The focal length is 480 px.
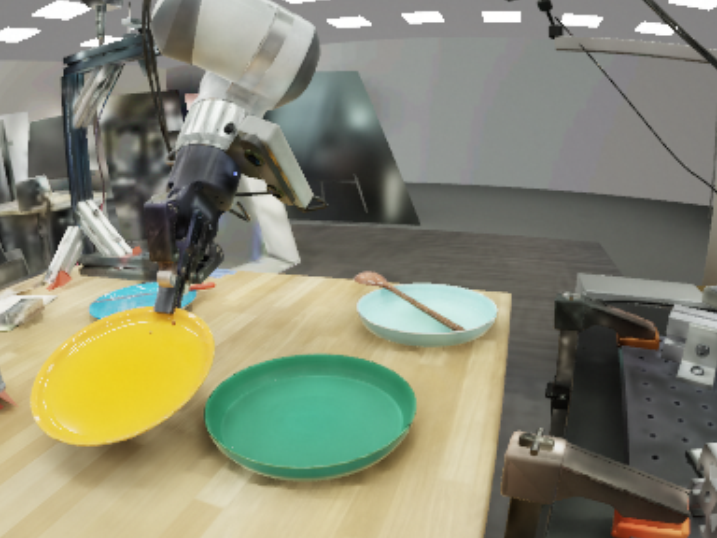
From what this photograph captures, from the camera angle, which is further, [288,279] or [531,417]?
[531,417]

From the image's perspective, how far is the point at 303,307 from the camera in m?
0.688

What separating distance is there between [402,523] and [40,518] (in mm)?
266

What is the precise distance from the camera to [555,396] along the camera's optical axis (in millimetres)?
462

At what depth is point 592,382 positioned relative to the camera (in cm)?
37.2

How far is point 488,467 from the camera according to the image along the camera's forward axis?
339 millimetres

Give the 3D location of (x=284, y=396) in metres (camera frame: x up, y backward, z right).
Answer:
(-0.122, -0.445, -0.071)

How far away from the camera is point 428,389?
18.08 inches

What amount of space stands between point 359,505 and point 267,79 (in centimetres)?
39.4

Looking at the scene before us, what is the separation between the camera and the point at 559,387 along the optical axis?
46.0 cm

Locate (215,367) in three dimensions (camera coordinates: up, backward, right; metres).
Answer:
(-0.108, -0.510, -0.159)

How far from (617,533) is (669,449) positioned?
3.74 inches

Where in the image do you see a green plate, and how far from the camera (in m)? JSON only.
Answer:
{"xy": [333, 408], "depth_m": 0.426}

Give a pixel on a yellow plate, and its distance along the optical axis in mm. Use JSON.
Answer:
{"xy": [98, 385], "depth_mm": 362}

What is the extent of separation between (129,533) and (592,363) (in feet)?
1.346

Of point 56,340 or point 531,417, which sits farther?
point 531,417

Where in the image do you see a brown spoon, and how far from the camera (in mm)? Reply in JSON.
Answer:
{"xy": [379, 279], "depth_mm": 704}

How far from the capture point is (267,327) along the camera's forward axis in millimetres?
617

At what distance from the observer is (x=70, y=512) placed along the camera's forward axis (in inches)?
10.88

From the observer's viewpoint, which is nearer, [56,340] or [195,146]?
[195,146]
